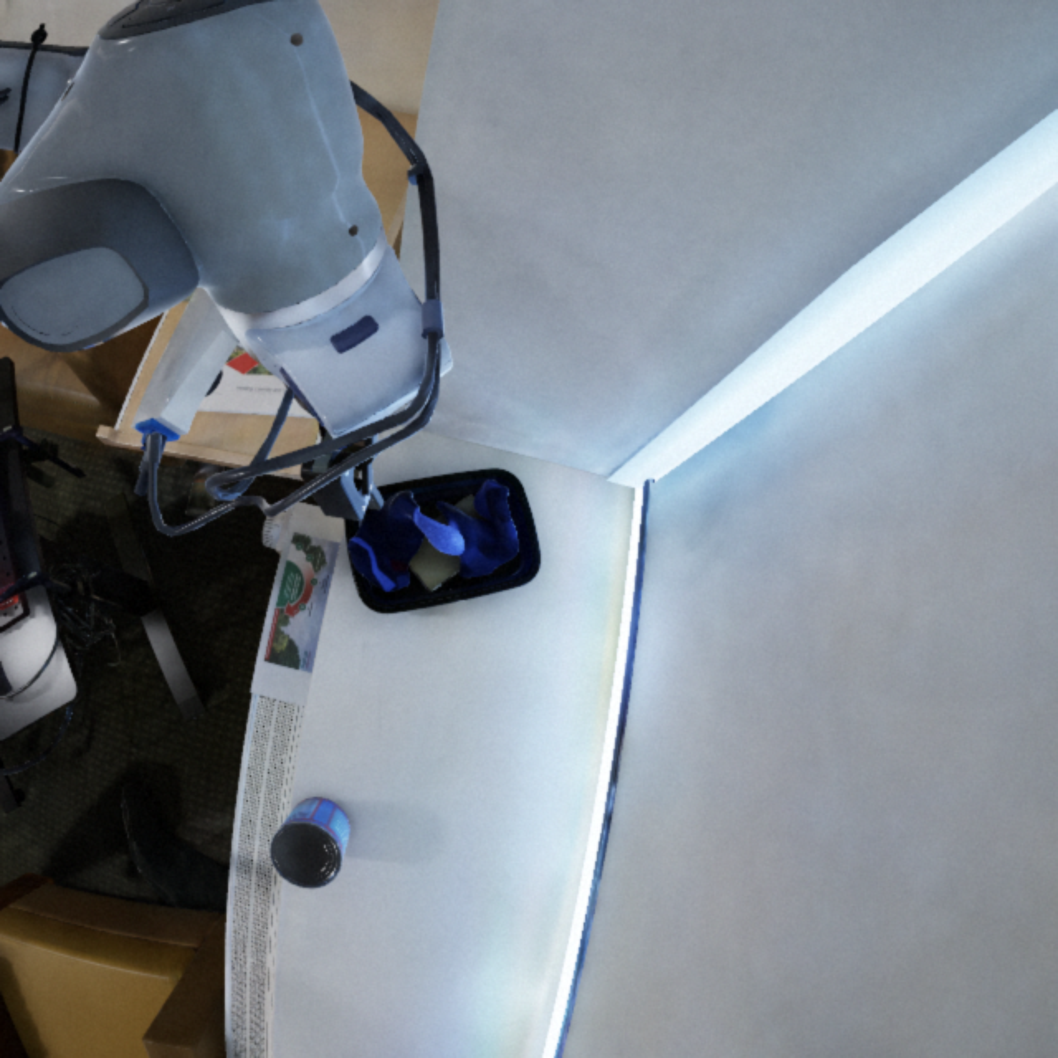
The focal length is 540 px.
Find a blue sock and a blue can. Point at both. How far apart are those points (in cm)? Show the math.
Blue sock: pixel (399, 543), depth ≈ 60.9 cm
Blue can: pixel (309, 840), depth ≈ 43.7 cm
Difference across the image ≈ 29.7 cm
Depth difference = 60.9 - 43.7 = 17.2 cm
Total distance = sqrt(difference across the image^2 + depth difference^2) = sqrt(29.7^2 + 17.2^2) = 34.3 cm
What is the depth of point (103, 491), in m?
1.223
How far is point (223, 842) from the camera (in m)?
1.092
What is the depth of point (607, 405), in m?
0.568
